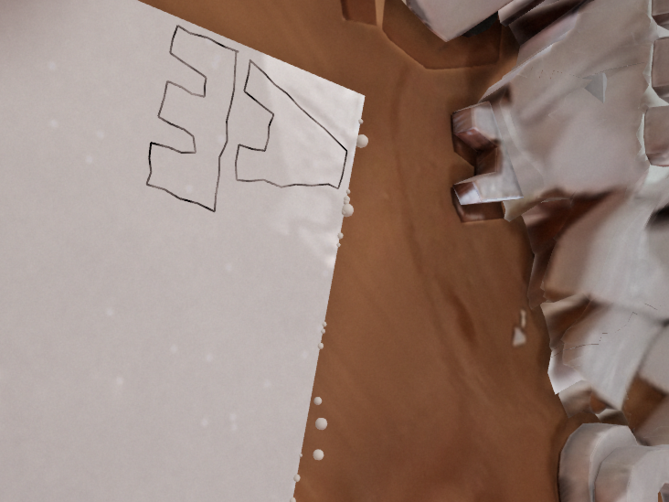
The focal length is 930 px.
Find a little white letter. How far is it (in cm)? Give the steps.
Pixel: (472, 119)
Endpoints: (459, 109), (492, 202)
Span in pixels = √((492 − 459)² + (202 − 109)²) = 99 px
True span ≈ 3.5 cm
Depth = focal length × true span / span in pixels = 930 × 3.5 / 99 = 32.9 cm
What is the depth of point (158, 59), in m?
0.241
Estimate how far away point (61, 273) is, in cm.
22.6
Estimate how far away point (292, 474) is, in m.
0.261
